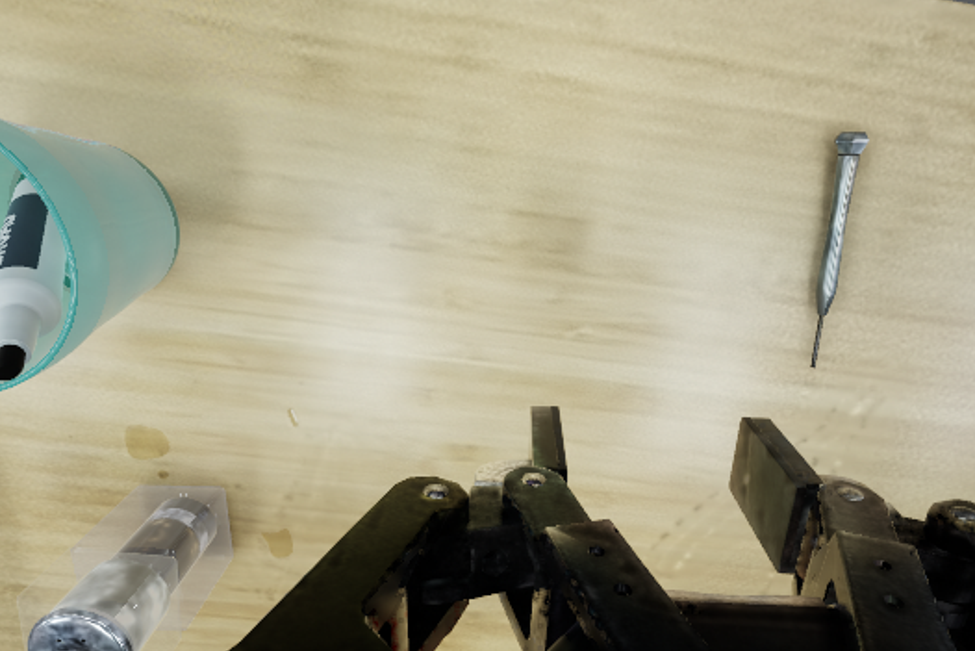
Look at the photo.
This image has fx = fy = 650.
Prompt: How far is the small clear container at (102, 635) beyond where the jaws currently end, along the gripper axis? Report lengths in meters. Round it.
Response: Roughly 0.01 m

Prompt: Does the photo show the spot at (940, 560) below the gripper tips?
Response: Yep

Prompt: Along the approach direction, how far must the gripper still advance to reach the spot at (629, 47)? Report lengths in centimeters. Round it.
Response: Roughly 10 cm

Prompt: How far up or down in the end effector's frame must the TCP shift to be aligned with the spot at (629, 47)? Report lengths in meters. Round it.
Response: 0.11 m up

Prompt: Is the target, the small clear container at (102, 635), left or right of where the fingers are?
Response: Left

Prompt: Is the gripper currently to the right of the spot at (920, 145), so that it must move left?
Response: Nope

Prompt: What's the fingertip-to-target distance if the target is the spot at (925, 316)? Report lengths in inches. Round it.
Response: Roughly 7 in

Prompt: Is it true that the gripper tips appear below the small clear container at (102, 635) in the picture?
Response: Nope

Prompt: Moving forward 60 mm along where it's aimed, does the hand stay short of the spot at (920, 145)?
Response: Yep

